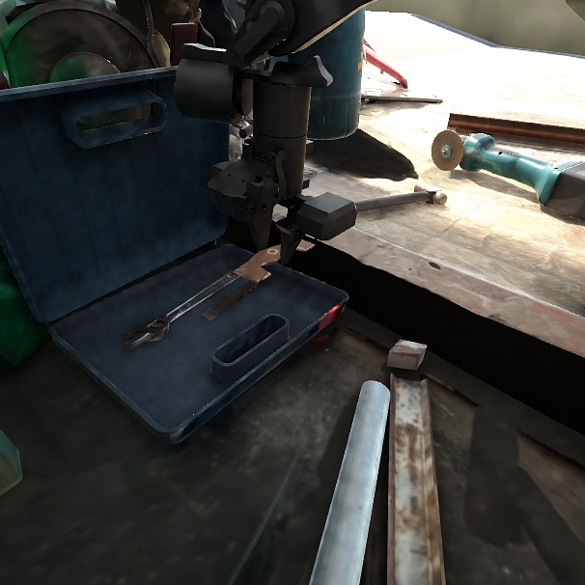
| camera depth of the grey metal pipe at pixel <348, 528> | 267 mm |
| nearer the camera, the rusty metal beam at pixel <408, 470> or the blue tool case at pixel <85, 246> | the rusty metal beam |
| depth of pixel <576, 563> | 294 mm |
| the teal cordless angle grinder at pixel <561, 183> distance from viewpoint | 689 mm |
